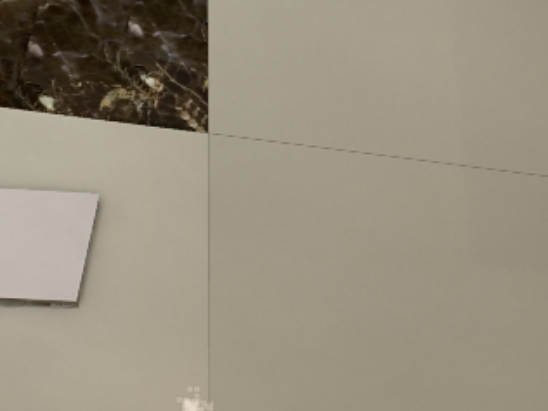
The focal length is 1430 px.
i need the depth for the point at (167, 136)
Options: 5.5 feet | 3.5 feet
5.5 feet
How far apart are the point at (28, 208) and the point at (430, 6) in real space, point to point?
Options: 2.1 feet | 1.3 feet
2.1 feet
Estimate the distance from the camera to the point at (430, 6).
Options: 6.2 feet | 11.9 feet
6.2 feet
From the camera, how far is the point at (359, 397)?
Options: 13.9 feet | 5.3 feet | 8.6 feet
5.3 feet
Now find how far the point at (500, 108) is from the point at (439, 221).
Options: 1.2 feet | 0.6 feet
0.6 feet
How far are the point at (167, 136) and the point at (155, 96) from each other?
Options: 0.1 feet | 0.2 feet
0.2 feet
Please report the distance between the lens and the point at (500, 108).
Options: 3.7 feet | 6.1 feet | 9.9 feet
6.1 feet
What's the depth of the point at (439, 221) in this frame?
Options: 9.5 feet | 5.8 feet
5.8 feet
